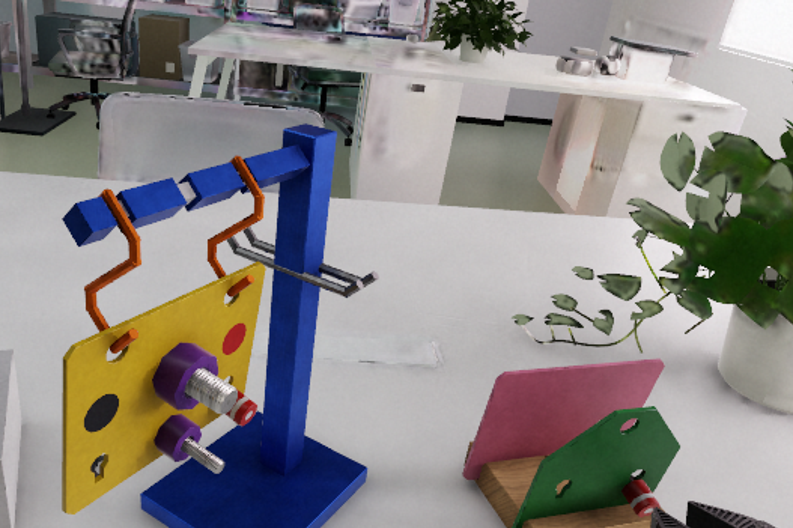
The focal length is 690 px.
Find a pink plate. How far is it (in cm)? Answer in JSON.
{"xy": [540, 418], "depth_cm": 62.1}
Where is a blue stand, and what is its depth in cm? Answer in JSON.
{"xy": [252, 521], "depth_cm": 55.9}
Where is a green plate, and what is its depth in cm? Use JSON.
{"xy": [617, 458], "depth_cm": 55.9}
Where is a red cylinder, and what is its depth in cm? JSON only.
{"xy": [637, 503], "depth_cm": 57.0}
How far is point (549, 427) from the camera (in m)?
0.633
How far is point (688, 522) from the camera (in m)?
0.542
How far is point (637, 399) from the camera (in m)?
0.643
